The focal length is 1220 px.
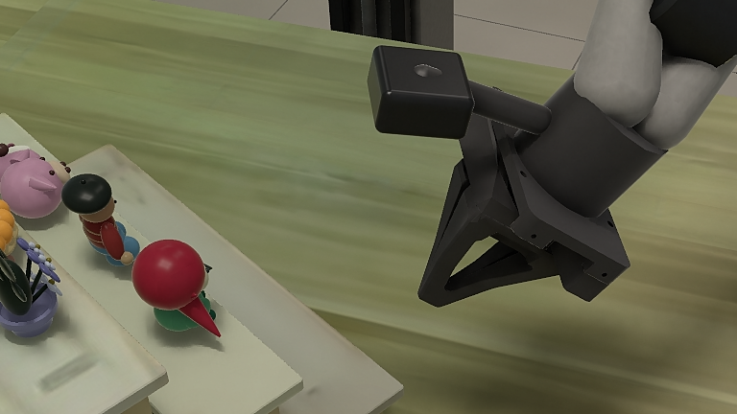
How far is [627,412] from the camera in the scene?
0.692 metres

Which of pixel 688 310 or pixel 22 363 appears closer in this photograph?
pixel 22 363

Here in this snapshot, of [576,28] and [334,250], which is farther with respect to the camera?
[576,28]

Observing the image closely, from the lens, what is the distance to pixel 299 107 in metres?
0.924

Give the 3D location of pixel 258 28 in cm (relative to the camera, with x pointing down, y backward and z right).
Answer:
(-14.8, -100.9, -9.1)

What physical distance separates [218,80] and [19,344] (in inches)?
18.06

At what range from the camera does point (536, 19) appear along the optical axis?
2.341m

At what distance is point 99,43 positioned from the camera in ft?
3.291

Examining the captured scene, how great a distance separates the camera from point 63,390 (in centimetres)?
50.5

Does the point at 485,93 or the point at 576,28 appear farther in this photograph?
the point at 576,28

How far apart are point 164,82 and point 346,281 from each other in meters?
0.271

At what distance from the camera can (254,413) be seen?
0.567 metres

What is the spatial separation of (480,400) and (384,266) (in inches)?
4.93

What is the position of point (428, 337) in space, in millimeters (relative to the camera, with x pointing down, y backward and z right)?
(80, -742, 37)

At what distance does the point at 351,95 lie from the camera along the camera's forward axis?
36.72 inches

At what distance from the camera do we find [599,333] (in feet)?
2.422

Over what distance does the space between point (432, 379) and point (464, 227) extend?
165 millimetres
